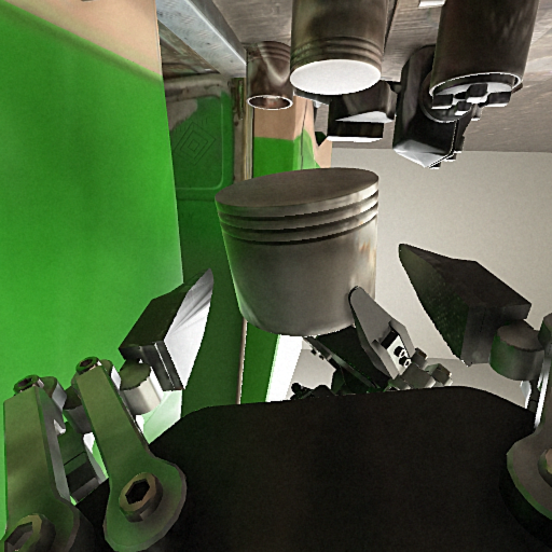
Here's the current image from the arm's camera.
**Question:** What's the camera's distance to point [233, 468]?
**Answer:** around 48 millimetres

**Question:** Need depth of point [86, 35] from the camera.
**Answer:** around 162 millimetres

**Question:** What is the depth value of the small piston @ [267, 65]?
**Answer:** around 321 millimetres

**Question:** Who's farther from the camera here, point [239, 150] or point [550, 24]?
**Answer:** point [239, 150]

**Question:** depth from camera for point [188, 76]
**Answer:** around 749 millimetres

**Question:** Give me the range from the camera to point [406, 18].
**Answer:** around 270 millimetres

